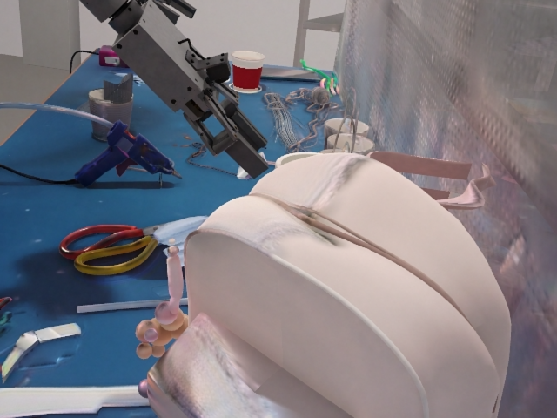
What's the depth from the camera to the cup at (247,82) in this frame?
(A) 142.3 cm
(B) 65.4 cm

A

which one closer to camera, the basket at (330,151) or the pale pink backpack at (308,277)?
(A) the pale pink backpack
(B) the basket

A

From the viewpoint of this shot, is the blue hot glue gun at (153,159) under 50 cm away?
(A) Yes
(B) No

B

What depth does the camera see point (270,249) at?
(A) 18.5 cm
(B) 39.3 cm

B

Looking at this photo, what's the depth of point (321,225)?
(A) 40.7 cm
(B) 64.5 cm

A

